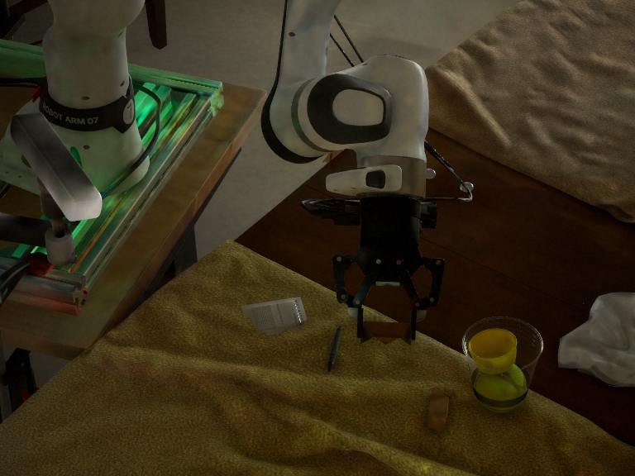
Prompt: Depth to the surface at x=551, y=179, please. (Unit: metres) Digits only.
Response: 2.87

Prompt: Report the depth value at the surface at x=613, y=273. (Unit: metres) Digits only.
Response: 2.73

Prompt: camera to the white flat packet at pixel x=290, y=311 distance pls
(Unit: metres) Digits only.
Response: 2.66

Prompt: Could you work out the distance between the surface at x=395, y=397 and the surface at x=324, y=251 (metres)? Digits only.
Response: 0.31

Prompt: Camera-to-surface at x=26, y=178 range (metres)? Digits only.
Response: 2.82

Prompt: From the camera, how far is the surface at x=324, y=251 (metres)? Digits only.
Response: 2.77

